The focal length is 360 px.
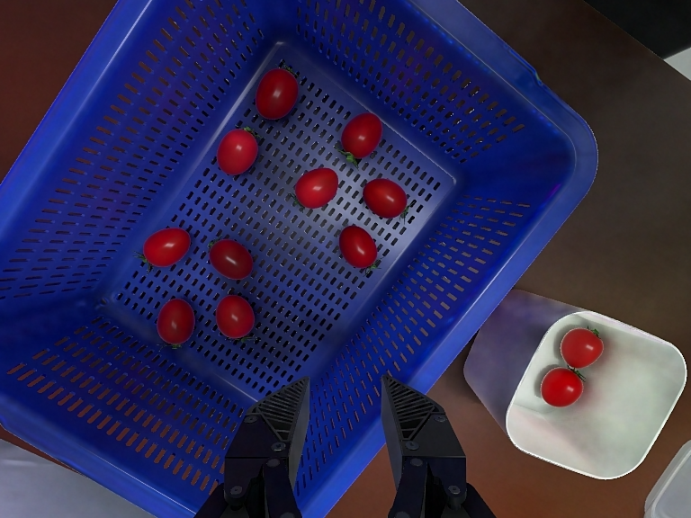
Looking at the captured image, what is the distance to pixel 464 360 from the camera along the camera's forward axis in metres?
0.342

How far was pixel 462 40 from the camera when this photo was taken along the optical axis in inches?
7.60

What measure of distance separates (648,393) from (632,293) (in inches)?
4.24

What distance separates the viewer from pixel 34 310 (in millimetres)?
253

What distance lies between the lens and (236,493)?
11.6 centimetres

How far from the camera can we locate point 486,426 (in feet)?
1.155

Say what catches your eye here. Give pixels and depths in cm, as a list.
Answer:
- blue basket (537, 173): 22.8 cm
- red grape tomato (241, 323): 28.7 cm

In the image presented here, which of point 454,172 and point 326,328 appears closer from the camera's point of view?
point 454,172

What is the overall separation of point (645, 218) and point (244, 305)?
14.67 inches

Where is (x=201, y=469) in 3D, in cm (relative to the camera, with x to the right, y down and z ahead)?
(-10.1, 14.7, 24.8)

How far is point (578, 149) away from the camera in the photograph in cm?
20.3

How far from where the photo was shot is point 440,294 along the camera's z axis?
0.797ft

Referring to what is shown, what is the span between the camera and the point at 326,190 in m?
0.277

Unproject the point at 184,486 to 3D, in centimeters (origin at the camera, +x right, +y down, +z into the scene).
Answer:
(-10.5, 14.9, 23.3)

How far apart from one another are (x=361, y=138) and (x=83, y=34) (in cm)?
24.3

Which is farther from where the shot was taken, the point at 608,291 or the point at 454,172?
the point at 608,291

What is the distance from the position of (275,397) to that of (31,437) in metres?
0.159

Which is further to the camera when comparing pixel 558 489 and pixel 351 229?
pixel 558 489
